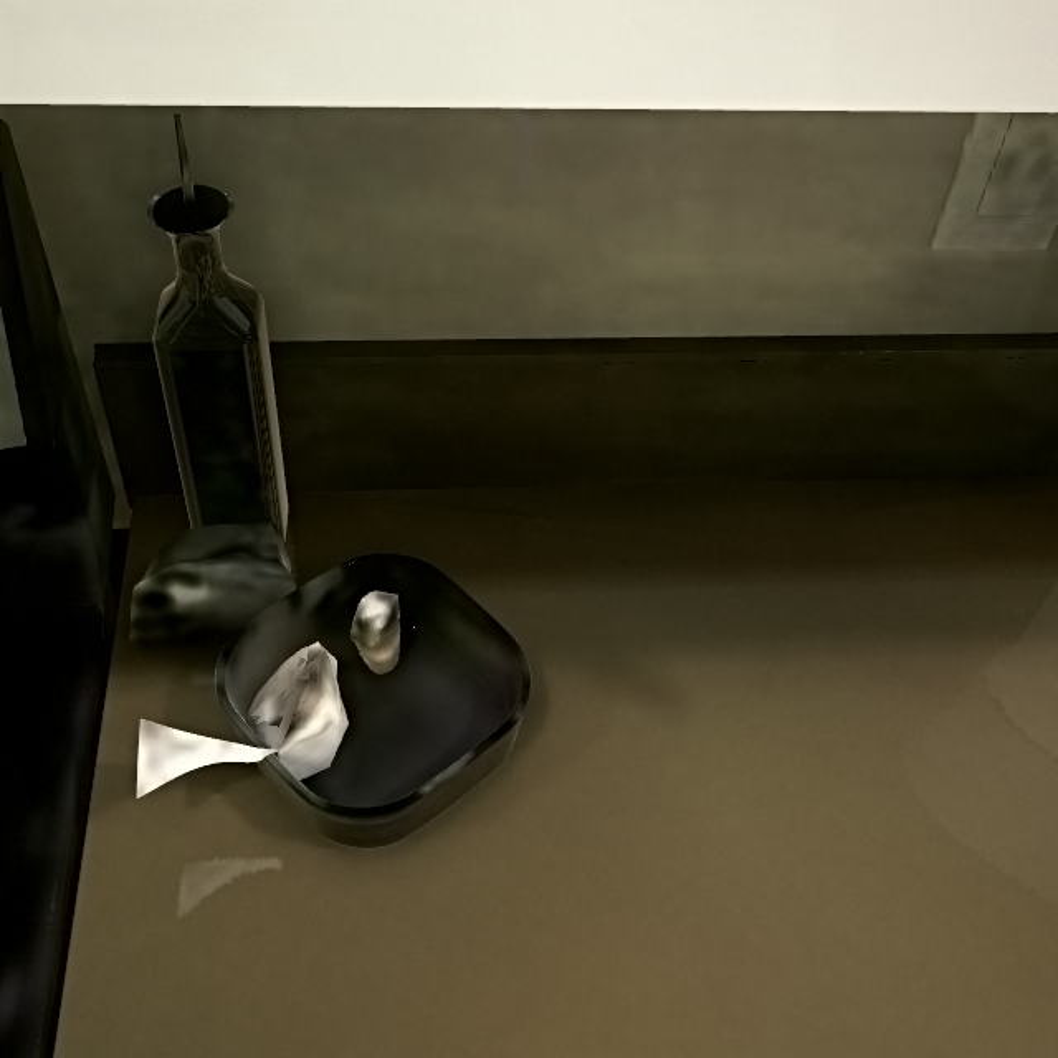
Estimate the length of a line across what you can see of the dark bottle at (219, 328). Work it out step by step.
Actual span ≈ 5.5 cm
Opposite edges: (152, 337), (266, 323)
Span in pixels = √((266 − 152)² + (337 − 323)²) = 115 px
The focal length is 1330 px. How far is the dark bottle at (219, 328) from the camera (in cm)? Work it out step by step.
Distance = focal length × actual span ÷ span in pixels = 1330 × 5.5 ÷ 115 = 63.6 cm
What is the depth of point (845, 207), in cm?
68.1
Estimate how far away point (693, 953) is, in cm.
62.1
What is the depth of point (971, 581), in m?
0.778
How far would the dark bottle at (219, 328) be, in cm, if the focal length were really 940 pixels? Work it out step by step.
Distance = focal length × actual span ÷ span in pixels = 940 × 5.5 ÷ 115 = 45.0 cm
